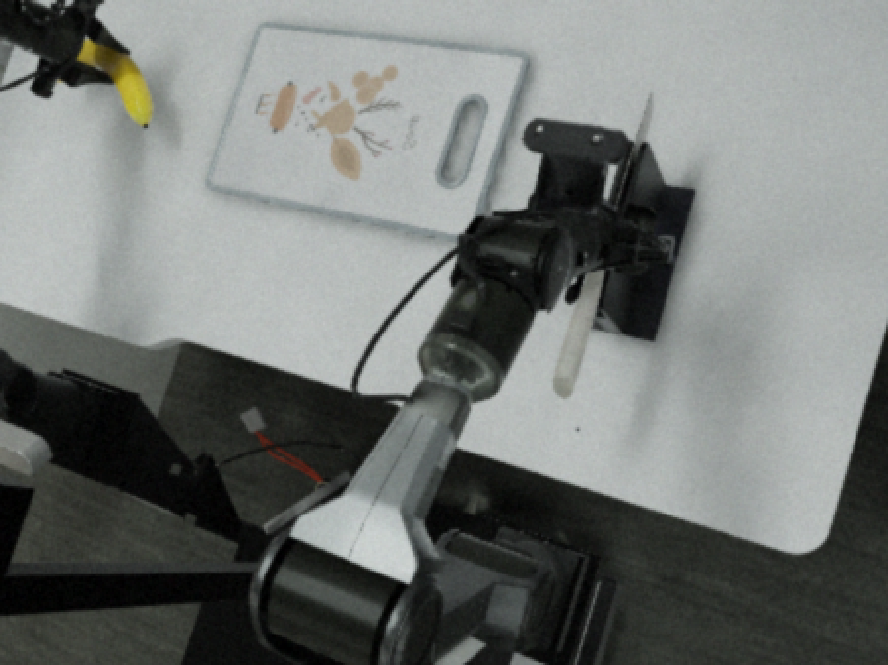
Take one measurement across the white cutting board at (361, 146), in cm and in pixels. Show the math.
True size: about 22.6 cm
Edges: (346, 220), (386, 35)
Size in pixels = sqrt((386 - 346)^2 + (220 - 35)^2) = 189 px
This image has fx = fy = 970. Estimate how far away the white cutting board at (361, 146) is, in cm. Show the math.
Depth = focal length * true size / size in pixels = 970 * 22.6 / 189 = 116.0 cm
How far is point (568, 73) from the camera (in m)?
1.04
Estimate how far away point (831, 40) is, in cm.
94.2
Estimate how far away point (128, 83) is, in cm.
119.3
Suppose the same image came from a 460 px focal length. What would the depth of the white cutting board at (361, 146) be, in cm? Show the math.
Depth = focal length * true size / size in pixels = 460 * 22.6 / 189 = 55.0 cm
